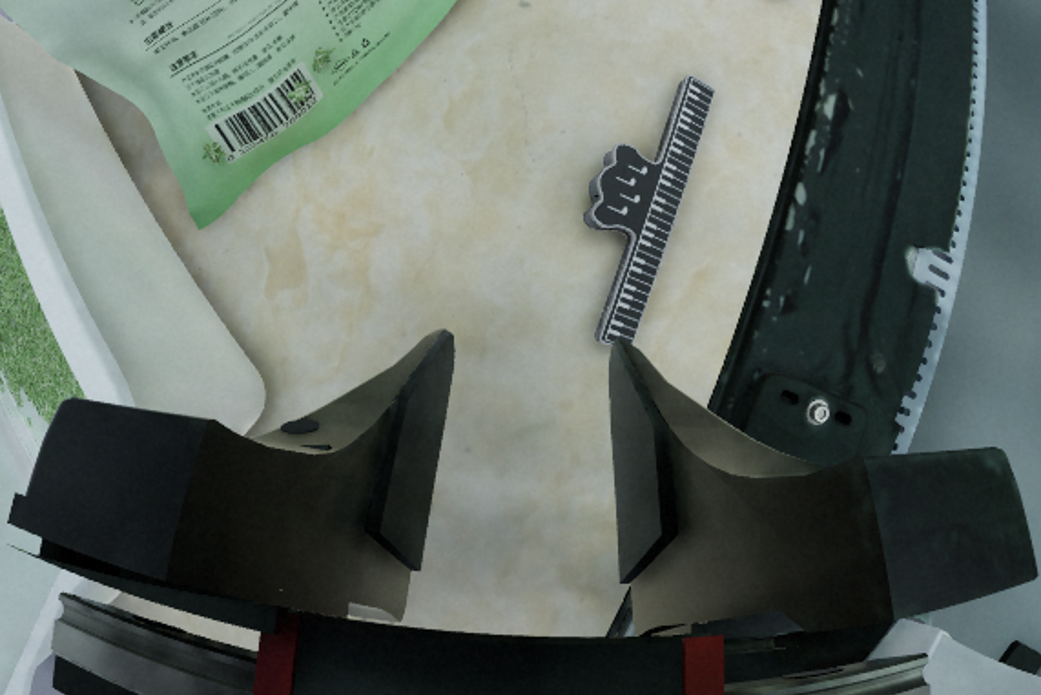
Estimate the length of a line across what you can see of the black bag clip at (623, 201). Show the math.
True size ≈ 4.6 cm
Edge pixels: (589, 191), (676, 218)
Size in the image = √((676 - 589)² + (218 - 191)²) = 91 px
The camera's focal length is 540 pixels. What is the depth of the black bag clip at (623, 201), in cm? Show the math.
Distance from the camera = focal length · true size / size in the image = 540 · 4.6 / 91 = 27.3 cm
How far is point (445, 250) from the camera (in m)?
0.273
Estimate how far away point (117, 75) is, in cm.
19.6
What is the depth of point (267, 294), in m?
0.280
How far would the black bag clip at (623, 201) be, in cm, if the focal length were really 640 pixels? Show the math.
Distance from the camera = focal length · true size / size in the image = 640 · 4.6 / 91 = 32.4 cm
